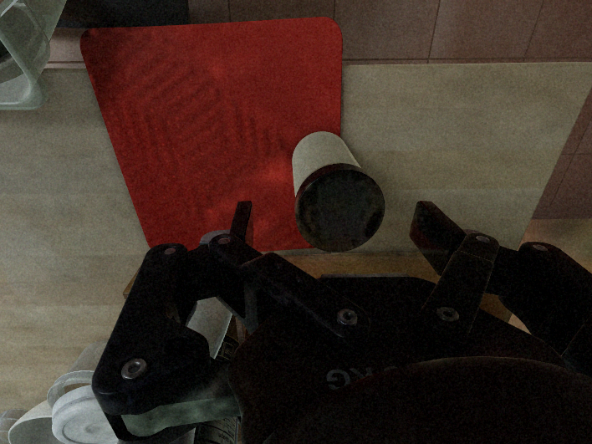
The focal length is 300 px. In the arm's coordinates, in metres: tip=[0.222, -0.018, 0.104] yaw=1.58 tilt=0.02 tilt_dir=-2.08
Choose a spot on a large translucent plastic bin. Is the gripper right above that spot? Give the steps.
Large translucent plastic bin: pixel (38, 22)
Going straight down, the gripper lands at: (325, 195)
Gap right in the image: about -0.192 m
Gap up in the image: about 0.090 m
Image right, in the arm's axes = (cos(yaw), sin(yaw)) = (cos(1.58), sin(1.58)) = (-0.009, 1.000)
Image up, in the arm's axes = (-sin(yaw), cos(yaw)) = (-1.000, -0.009)
Move = gap right * image right + gap up * image up = -0.192 * (-0.009, 1.000) + 0.090 * (-1.000, -0.009) = (-0.088, -0.193) m
New position = tip + move = (0.222, -0.018) + (-0.088, -0.193) = (0.134, -0.211) m
Distance to move = sqrt((-0.088)^2 + (-0.193)^2) = 0.212 m
Lined up (within 0.02 m)? 0.212 >= 0.02, so no
